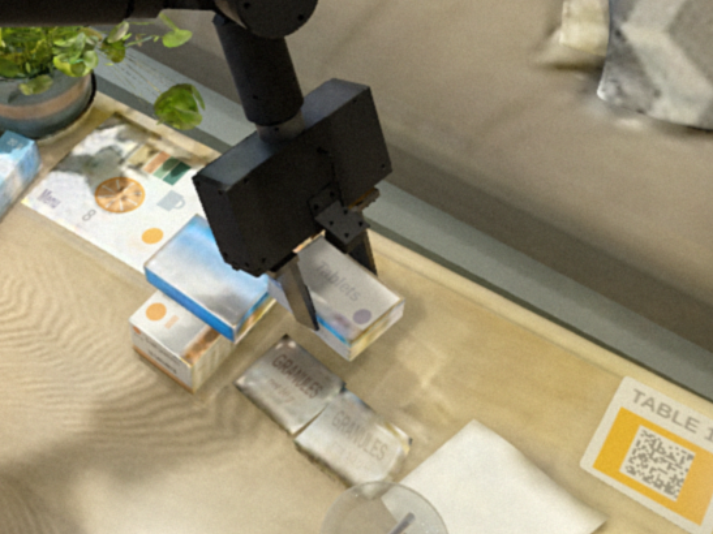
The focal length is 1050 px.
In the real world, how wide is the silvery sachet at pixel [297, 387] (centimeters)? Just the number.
7

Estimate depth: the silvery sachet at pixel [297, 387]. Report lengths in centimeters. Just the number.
93

